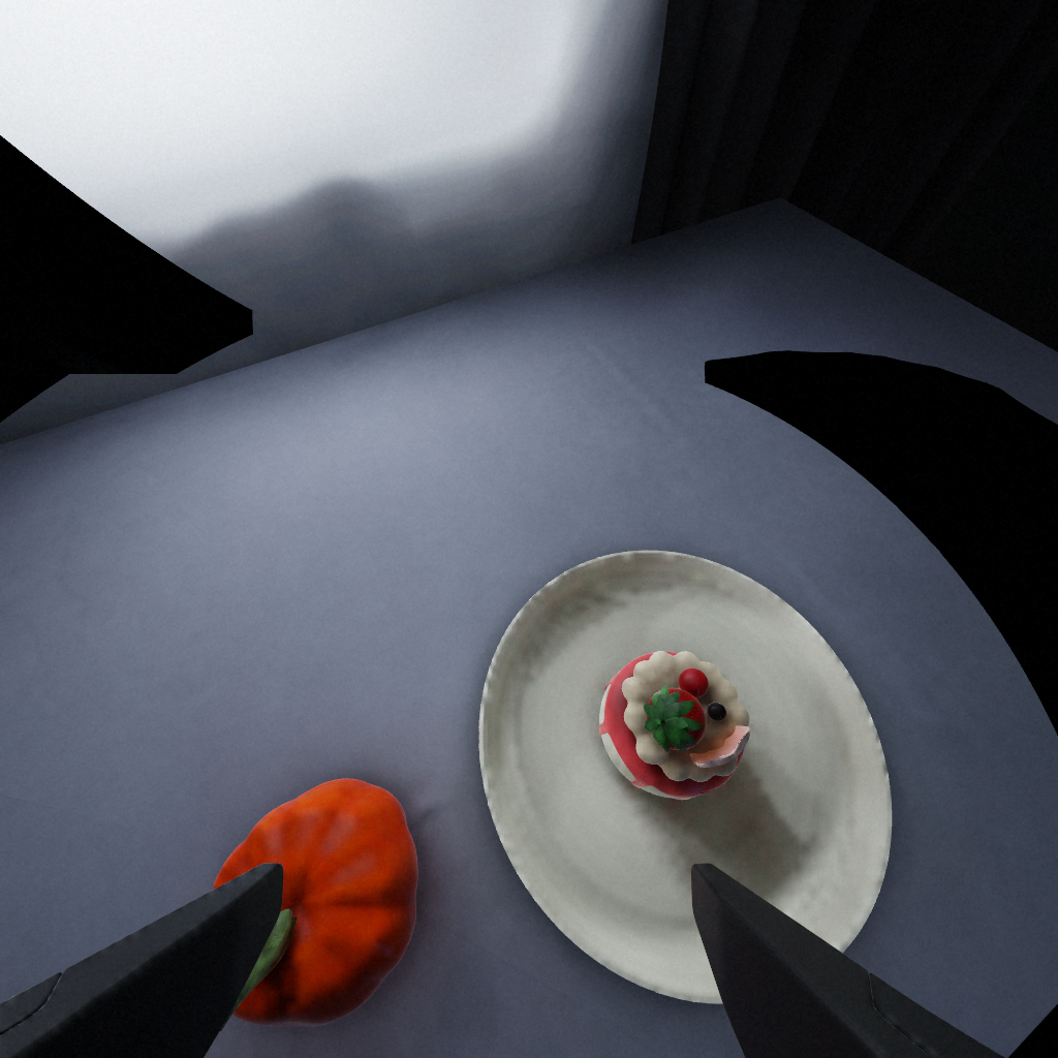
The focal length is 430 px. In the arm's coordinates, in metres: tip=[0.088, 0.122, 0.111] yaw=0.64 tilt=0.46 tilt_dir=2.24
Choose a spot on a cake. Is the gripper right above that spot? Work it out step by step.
Cake: at (655, 716)
Spot straight below the gripper: (513, 838)
Offset right in the image ≈ 0.061 m
Offset up in the image ≈ 0.045 m
Image right, in the arm's axes = (cos(yaw), sin(yaw)) = (cos(0.64), sin(0.64)) = (0.802, 0.597)
Image up, in the arm's axes = (-sin(yaw), cos(yaw)) = (-0.597, 0.802)
Move = offset right × image right + offset up × image up = 0.061 × (0.802, 0.597) + 0.045 × (-0.597, 0.802) = (0.022, 0.073) m
New position = tip + move = (0.088, 0.122) + (0.022, 0.073) = (0.110, 0.195) m
Length of the move = √(0.022² + 0.073²) = 0.076 m
Lined up (within 0.02 m)? 0.076 ≥ 0.02, so no
